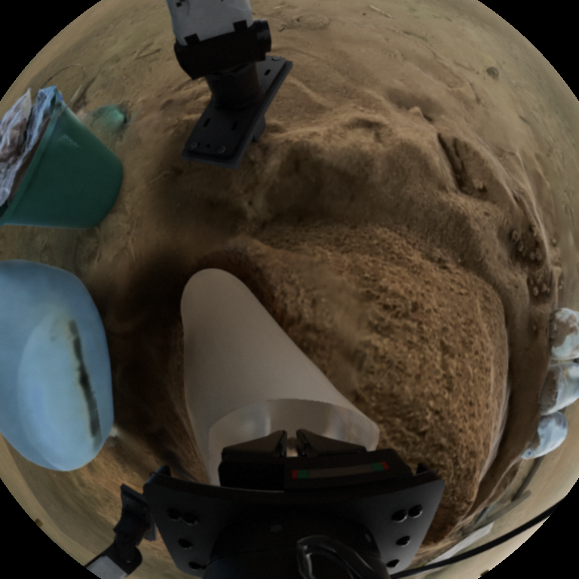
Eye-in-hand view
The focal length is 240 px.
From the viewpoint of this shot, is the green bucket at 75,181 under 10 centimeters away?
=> no
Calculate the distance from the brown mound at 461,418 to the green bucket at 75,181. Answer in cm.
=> about 63.8 centimeters
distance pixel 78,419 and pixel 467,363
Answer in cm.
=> about 57.2 centimeters
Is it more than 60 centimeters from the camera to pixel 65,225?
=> no
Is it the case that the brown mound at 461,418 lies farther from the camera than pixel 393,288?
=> no
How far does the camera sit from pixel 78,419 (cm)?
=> about 23.9 centimeters
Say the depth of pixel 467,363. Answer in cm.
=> about 21.4 centimeters
